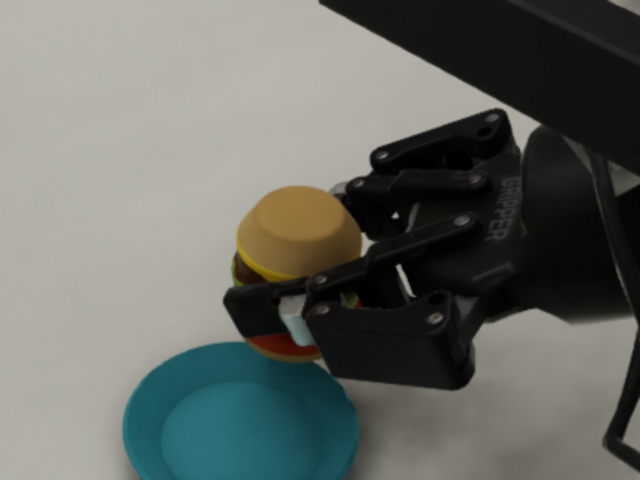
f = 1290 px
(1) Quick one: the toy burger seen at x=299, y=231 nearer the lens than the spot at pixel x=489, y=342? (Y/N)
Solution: Y
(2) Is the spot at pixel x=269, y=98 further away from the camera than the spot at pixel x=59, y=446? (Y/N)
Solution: Y
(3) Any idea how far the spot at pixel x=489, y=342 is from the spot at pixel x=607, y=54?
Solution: About 14.6 inches
